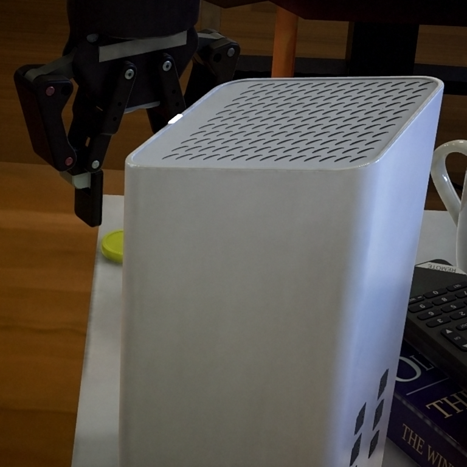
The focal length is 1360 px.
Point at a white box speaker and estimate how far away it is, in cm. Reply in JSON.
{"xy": [295, 334], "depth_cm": 51.9}
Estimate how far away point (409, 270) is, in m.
0.583
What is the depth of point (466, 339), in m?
0.680
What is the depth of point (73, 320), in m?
1.891
